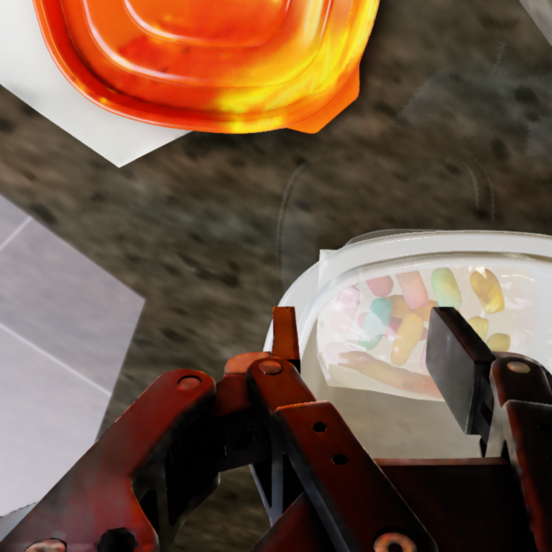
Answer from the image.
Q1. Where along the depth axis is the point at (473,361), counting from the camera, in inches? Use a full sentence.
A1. The range from the camera to the point at (473,361) is 5 in.

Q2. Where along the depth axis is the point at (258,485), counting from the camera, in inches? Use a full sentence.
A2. The range from the camera to the point at (258,485) is 5 in.

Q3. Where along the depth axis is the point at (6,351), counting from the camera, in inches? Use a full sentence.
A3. The range from the camera to the point at (6,351) is 13 in.

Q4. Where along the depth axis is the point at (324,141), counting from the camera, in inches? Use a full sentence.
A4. The range from the camera to the point at (324,141) is 11 in.

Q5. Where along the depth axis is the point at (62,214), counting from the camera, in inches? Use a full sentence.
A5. The range from the camera to the point at (62,214) is 11 in.

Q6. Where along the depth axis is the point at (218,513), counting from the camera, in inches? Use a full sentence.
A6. The range from the camera to the point at (218,513) is 16 in.

